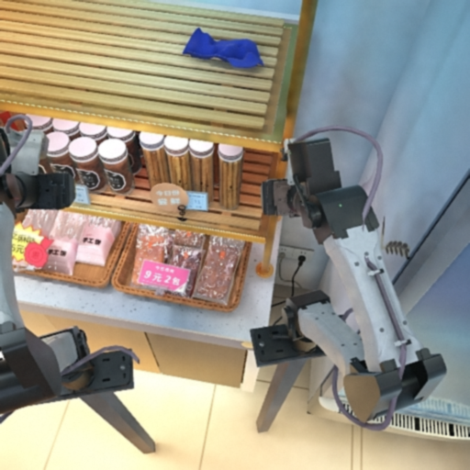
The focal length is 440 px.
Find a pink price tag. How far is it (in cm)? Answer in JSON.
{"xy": [168, 278], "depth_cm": 128.6}
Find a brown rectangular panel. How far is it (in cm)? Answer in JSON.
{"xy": [222, 366], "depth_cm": 158.5}
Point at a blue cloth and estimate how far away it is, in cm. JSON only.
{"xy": [247, 55], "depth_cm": 88.8}
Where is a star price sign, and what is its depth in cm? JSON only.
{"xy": [29, 242], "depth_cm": 129.2}
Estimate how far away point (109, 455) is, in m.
1.750
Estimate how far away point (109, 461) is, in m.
1.740
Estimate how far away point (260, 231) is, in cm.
110.5
